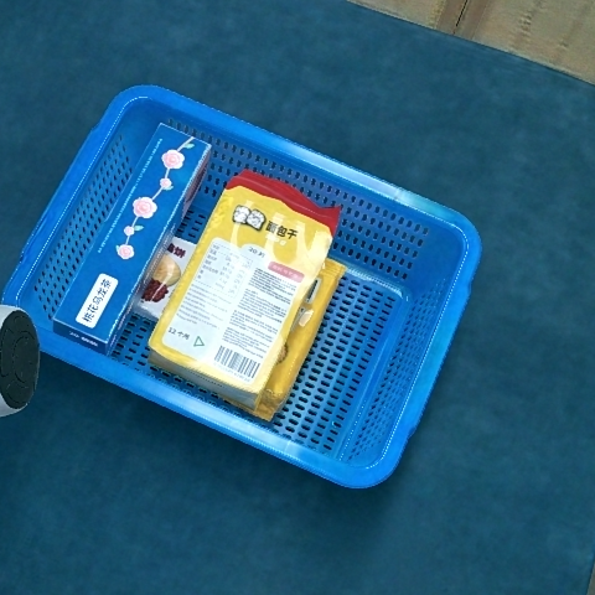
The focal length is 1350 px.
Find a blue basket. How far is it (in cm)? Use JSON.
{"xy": [451, 239], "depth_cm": 116.5}
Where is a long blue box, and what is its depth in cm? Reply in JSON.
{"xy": [144, 207], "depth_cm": 115.0}
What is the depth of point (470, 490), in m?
1.170
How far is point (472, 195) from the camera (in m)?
1.293
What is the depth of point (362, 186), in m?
1.165
